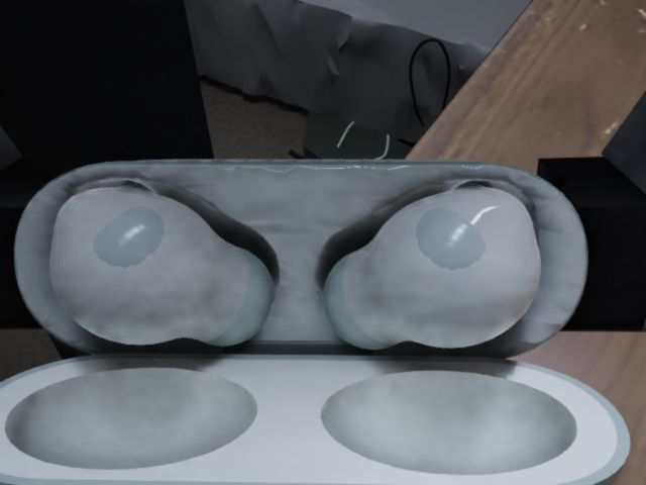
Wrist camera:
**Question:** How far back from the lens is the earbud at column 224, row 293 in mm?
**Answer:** 70 millimetres

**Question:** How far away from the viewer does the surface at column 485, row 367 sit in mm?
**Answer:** 73 millimetres

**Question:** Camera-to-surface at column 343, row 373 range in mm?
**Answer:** 72 millimetres

